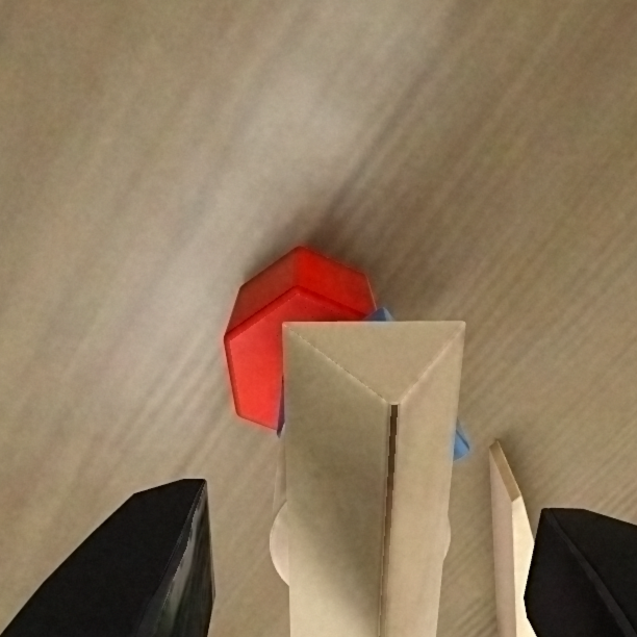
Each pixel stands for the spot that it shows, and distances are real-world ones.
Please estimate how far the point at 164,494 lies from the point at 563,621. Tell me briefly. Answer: Just about 59 millimeters.
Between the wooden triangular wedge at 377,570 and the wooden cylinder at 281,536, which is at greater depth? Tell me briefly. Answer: The wooden cylinder is farther.
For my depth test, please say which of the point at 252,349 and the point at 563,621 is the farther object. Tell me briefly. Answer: The point at 252,349, I'd say.
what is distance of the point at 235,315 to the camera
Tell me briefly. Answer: The camera is 161 millimeters from the point at 235,315.
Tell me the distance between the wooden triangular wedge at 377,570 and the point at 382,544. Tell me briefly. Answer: ~5 millimeters
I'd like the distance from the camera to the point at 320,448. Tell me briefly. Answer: Close to 83 millimeters.
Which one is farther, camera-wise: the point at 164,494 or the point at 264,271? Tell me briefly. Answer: The more distant is the point at 264,271.
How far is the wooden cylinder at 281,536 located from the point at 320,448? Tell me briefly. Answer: I'd say 26 millimeters.
